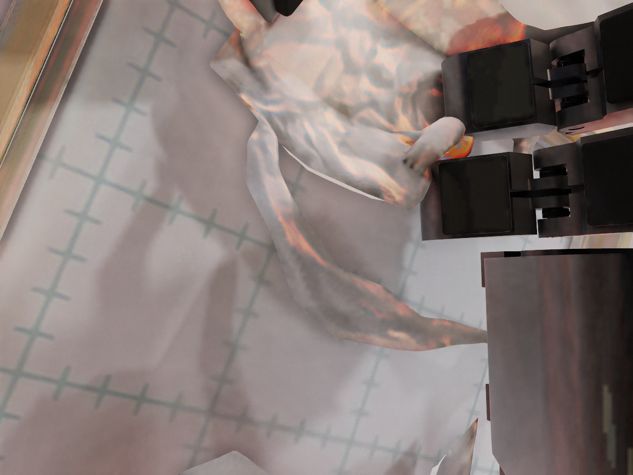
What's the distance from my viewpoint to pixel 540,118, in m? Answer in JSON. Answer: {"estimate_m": 0.130}
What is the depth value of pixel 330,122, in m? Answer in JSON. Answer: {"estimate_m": 0.133}
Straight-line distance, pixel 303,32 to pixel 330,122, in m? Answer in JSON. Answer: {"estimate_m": 0.024}
